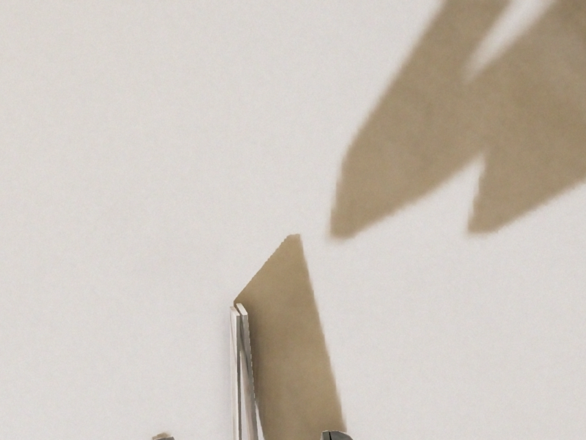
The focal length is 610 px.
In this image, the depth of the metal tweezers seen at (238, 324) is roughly 0.11 m.
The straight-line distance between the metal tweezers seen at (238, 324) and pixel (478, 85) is 0.06 m.
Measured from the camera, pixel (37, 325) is 0.11 m away.
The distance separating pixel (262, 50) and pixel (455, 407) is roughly 0.08 m.
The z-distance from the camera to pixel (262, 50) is 0.11 m.
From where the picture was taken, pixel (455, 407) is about 0.12 m away.
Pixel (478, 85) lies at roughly 0.11 m from the camera.
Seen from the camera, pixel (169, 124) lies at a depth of 0.11 m.
